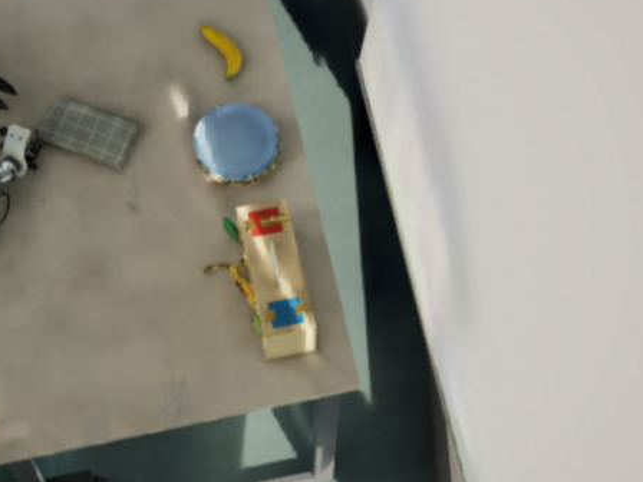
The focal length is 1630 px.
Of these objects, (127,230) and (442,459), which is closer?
(127,230)

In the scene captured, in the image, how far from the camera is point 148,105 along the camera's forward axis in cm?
378.2

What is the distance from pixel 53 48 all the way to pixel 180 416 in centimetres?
96.7

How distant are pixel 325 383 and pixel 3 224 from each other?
0.81 meters

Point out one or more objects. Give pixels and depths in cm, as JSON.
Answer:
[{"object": "wooden lock box", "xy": [260, 225], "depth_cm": 351.1}, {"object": "grey plaid pouch", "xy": [109, 132], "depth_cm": 372.0}, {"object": "yellow banana", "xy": [234, 53], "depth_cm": 380.5}, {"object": "blue plate", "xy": [249, 129], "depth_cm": 371.1}]

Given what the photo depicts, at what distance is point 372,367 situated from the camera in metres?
4.35

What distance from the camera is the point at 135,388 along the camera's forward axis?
3501 millimetres

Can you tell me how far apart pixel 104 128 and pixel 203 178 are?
0.841 ft

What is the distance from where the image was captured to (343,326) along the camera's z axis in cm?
356.7

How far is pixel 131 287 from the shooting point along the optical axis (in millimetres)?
3595

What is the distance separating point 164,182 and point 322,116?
1041 millimetres

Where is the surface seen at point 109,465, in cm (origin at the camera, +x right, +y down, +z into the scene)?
(-55.0, 58.3, 422.4)

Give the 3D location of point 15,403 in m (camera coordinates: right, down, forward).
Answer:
(-0.656, 0.349, 3.482)

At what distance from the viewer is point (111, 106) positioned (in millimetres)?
3779

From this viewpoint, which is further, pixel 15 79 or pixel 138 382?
pixel 15 79

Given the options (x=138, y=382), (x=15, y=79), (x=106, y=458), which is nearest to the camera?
(x=138, y=382)

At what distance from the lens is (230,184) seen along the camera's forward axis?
3.67 meters

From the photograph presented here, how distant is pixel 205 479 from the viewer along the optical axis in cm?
421.3
